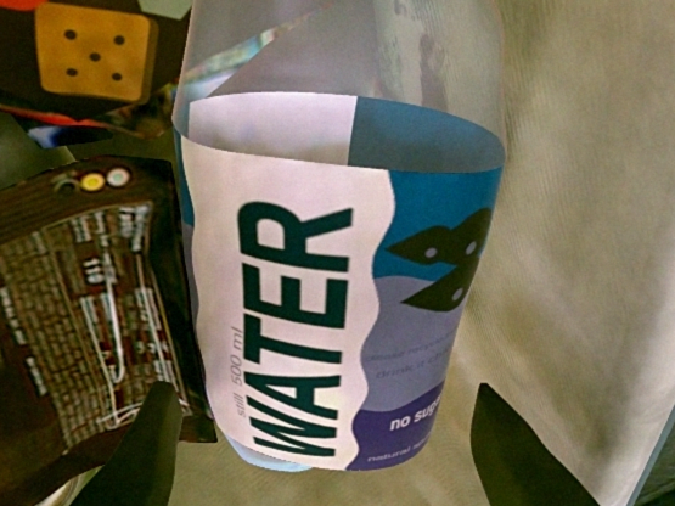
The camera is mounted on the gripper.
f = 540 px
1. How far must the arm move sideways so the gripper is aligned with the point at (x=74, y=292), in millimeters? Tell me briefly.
From here, 64 millimeters left.
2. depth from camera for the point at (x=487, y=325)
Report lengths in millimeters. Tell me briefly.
Maybe 168 millimeters.
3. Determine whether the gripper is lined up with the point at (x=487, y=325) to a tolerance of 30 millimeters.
no
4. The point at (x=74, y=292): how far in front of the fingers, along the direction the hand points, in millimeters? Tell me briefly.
The point at (x=74, y=292): 13 millimeters.
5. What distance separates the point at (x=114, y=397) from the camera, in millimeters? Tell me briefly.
161 millimeters from the camera.
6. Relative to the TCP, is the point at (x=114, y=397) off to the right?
no
